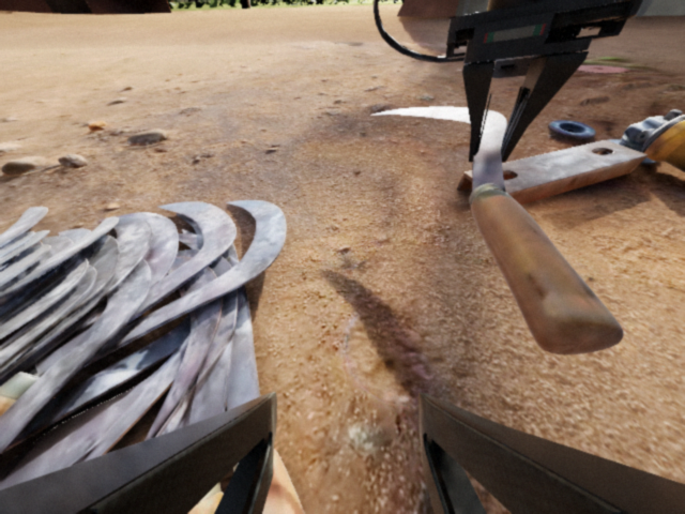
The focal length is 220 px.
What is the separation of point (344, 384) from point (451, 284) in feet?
0.56

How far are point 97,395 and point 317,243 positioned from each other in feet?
0.83

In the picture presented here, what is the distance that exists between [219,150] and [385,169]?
0.39 metres

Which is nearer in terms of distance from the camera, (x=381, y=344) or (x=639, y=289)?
(x=381, y=344)

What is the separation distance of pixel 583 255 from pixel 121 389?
0.55 m

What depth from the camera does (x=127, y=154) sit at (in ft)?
1.62

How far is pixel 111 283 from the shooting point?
0.754 feet

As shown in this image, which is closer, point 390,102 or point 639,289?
point 639,289

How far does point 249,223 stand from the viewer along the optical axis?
347 millimetres

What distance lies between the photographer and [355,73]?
38.24 inches

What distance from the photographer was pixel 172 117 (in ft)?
2.17

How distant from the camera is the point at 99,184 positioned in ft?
1.37

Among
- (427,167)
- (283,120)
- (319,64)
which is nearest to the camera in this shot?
(427,167)

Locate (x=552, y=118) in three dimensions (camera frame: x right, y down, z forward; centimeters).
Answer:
(56.7, -37.4, 58.9)

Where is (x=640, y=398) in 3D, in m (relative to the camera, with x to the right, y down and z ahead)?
(0.255, 0.121, 0.187)

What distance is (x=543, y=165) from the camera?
0.38 meters

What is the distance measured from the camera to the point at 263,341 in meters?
0.22
